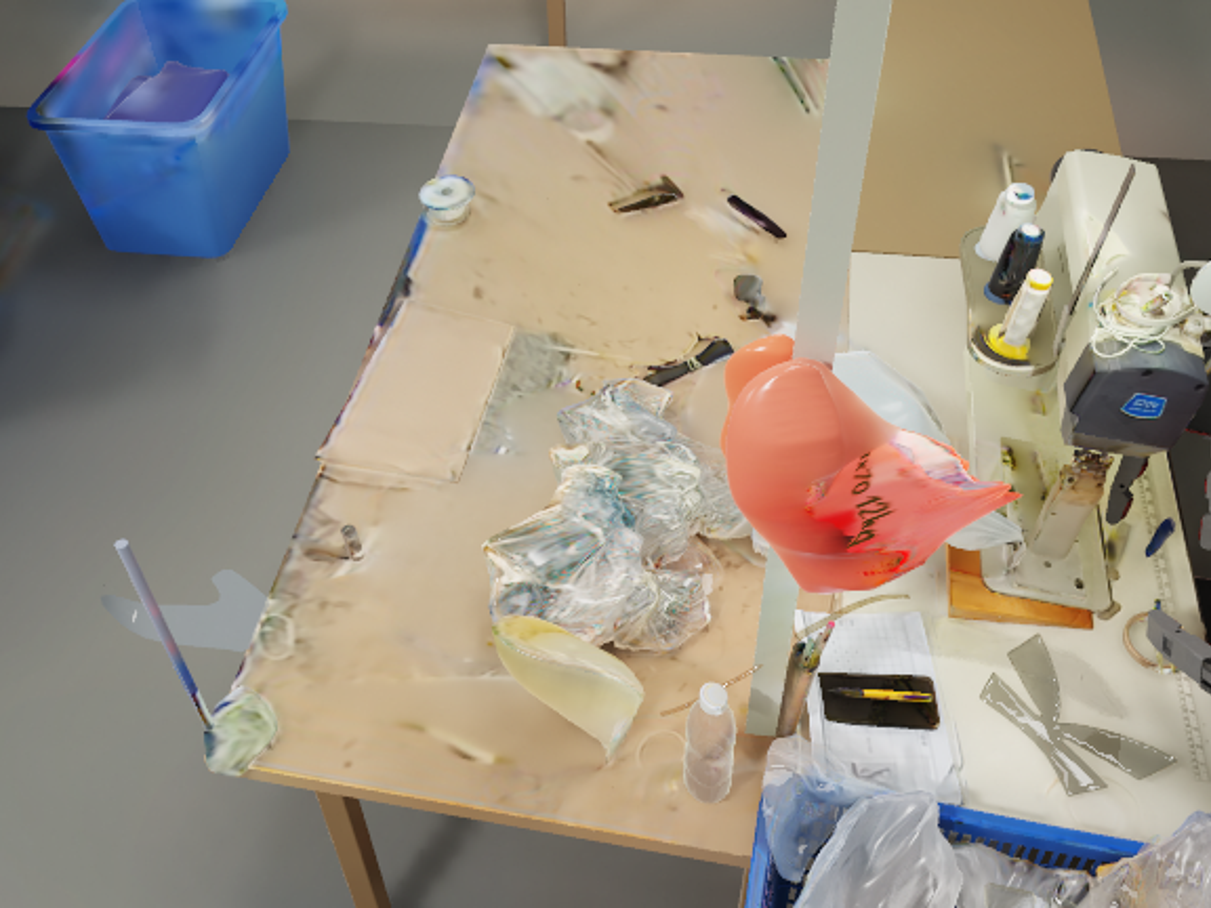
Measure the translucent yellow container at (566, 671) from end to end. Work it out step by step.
Physical size ~ 20.4 cm
Edges: (509, 615), (630, 728)
Apparent size = sqrt((630 - 509)**2 + (728 - 615)**2) = 166 px
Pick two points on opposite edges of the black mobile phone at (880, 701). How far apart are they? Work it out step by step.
Physical size ~ 14.9 cm
Edges: (822, 699), (937, 703)
Apparent size = sqrt((937 - 822)**2 + (703 - 699)**2) = 115 px
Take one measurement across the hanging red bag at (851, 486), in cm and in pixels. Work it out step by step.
Physical size ~ 18.3 cm
Edges: (792, 576), (893, 424)
Apparent size = sqrt((893 - 792)**2 + (576 - 424)**2) = 182 px
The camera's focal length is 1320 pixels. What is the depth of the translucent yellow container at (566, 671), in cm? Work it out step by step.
Depth = focal length * physical size / apparent size = 1320 * 20.4 / 166 = 162.2 cm
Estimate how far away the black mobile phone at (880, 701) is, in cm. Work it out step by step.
Depth = focal length * physical size / apparent size = 1320 * 14.9 / 115 = 171.0 cm
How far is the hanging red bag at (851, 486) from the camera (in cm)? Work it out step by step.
Depth = focal length * physical size / apparent size = 1320 * 18.3 / 182 = 132.7 cm
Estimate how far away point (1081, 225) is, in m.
1.721
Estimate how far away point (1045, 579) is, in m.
1.829
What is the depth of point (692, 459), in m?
1.963
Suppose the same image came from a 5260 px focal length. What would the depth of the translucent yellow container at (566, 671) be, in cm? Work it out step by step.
Depth = focal length * physical size / apparent size = 5260 * 20.4 / 166 = 646.4 cm
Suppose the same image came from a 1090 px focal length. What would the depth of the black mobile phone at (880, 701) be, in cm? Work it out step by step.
Depth = focal length * physical size / apparent size = 1090 * 14.9 / 115 = 141.2 cm
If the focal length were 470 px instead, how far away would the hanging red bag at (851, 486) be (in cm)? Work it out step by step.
Depth = focal length * physical size / apparent size = 470 * 18.3 / 182 = 47.3 cm
